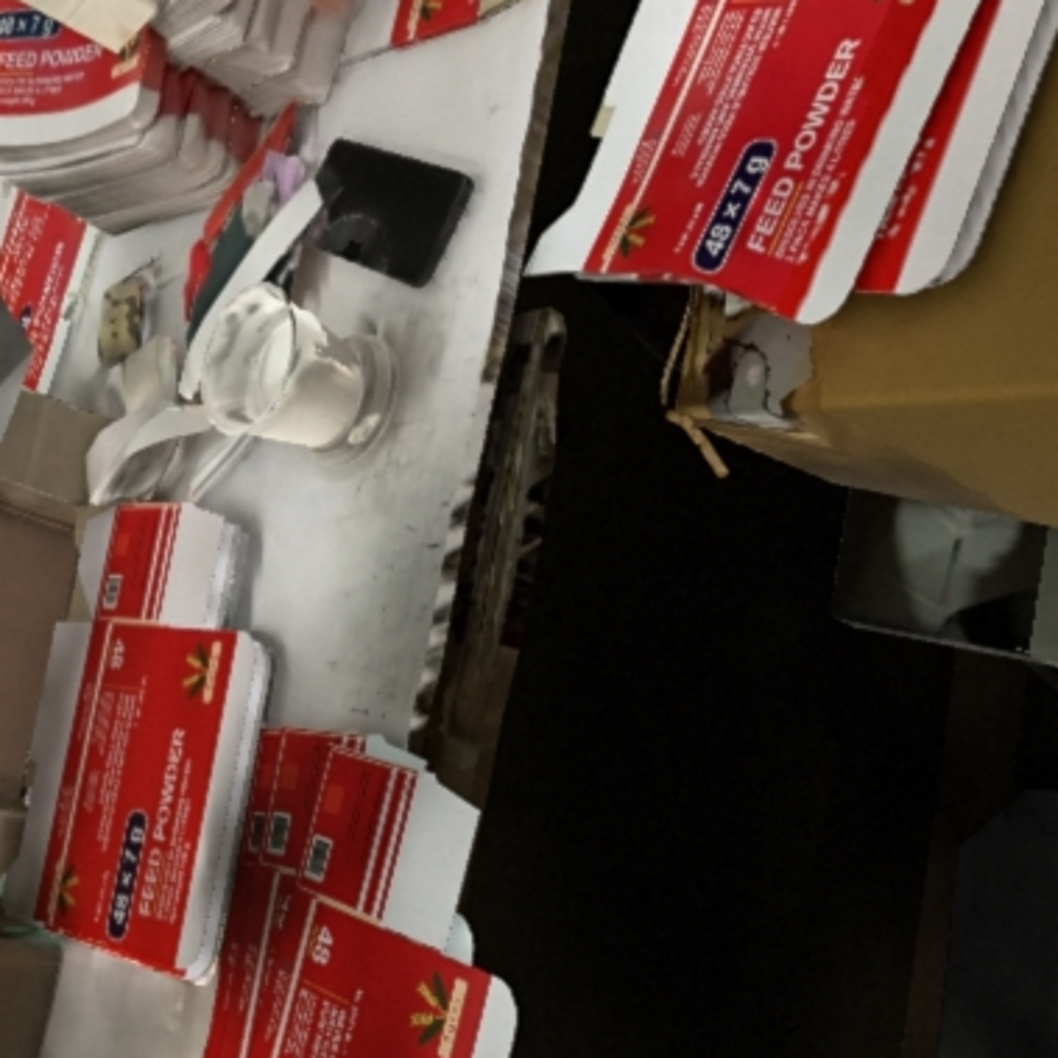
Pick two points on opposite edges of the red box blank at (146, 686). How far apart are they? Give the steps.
True size ≈ 31.2 cm
Opposite edges: (98, 943), (182, 502)
Size in the image = √((182 − 98)² + (943 − 502)²) = 449 px
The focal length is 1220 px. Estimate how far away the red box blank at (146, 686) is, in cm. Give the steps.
Distance from the camera = focal length × true size / size in the image = 1220 × 31.2 / 449 = 84.8 cm
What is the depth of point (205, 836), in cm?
79.3
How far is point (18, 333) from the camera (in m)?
0.558
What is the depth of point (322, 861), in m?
0.723
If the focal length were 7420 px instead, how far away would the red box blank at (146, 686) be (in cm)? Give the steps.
Distance from the camera = focal length × true size / size in the image = 7420 × 31.2 / 449 = 515.6 cm
